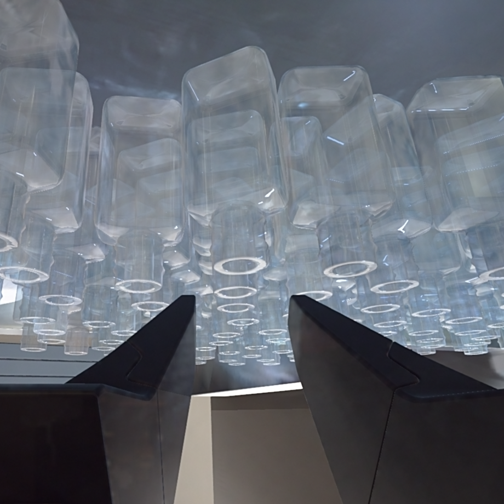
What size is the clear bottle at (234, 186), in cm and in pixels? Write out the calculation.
True size ≈ 8.1 cm
Edge pixels: (219, 57), (245, 274)
Apparent size = √((245 − 219)² + (274 − 57)²) = 219 px
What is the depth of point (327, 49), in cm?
14.7
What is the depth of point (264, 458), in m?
1.58
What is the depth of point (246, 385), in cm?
136.7
